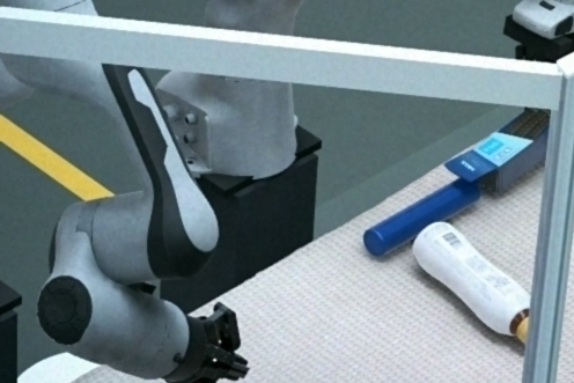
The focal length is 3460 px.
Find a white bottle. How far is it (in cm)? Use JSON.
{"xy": [480, 281], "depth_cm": 420.5}
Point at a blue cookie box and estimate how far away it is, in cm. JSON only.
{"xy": [494, 164], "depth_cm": 439.7}
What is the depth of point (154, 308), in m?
3.70
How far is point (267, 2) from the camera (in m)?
4.27
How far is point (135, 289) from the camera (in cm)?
371.3
